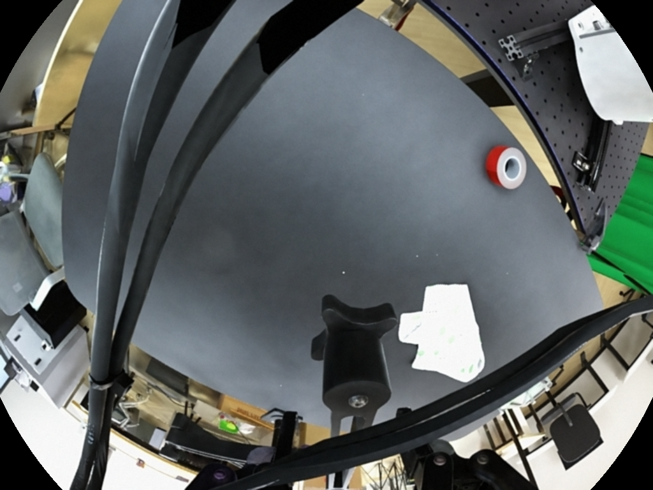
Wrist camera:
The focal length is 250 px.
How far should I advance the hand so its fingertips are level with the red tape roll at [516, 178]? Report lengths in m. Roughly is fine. The red tape roll at [516, 178] is 0.13 m ahead.
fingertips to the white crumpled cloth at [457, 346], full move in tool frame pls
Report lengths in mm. Using the gripper's own axes, the move from the fingertips to the white crumpled cloth at [457, 346] is 206 mm right, 89 mm down and 229 mm forward.
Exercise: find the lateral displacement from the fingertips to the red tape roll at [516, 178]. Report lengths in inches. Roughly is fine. Close to 9 in right.
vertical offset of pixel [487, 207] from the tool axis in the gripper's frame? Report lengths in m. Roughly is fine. The TCP, moving up or down in the tool frame to center on pixel [487, 207], needs to go 0.13 m up.
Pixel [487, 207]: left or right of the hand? Right, as far as I can tell.
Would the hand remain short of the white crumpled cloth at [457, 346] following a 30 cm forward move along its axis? no
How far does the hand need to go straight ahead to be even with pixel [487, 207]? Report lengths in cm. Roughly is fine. Pixel [487, 207] is 17 cm ahead.
